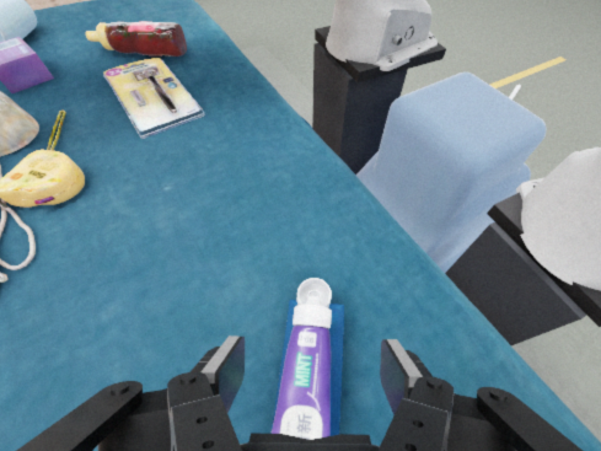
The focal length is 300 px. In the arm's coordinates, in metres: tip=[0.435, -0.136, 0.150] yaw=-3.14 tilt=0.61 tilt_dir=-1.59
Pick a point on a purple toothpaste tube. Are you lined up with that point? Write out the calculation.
Purple toothpaste tube: pixel (309, 398)
Spot straight below the gripper: (310, 382)
Offset right in the picture ≈ -0.001 m
Offset up in the picture ≈ -0.011 m
Picture right, in the arm's axes = (cos(yaw), sin(yaw)) = (cos(-3.14), sin(-3.14)) = (-1.000, -0.002)
Picture up, in the arm's axes = (-sin(yaw), cos(yaw)) = (0.002, -1.000)
Move = offset right * picture right + offset up * picture up = -0.001 * (-1.000, -0.002) + (-0.011) * (0.002, -1.000) = (0.001, 0.011) m
Goal = tip + move = (0.435, -0.136) + (0.001, 0.011) = (0.436, -0.125) m
Length of the move = sqrt(0.001^2 + 0.011^2) = 0.011 m
Lined up (within 0.02 m)? 0.011 < 0.02, so yes
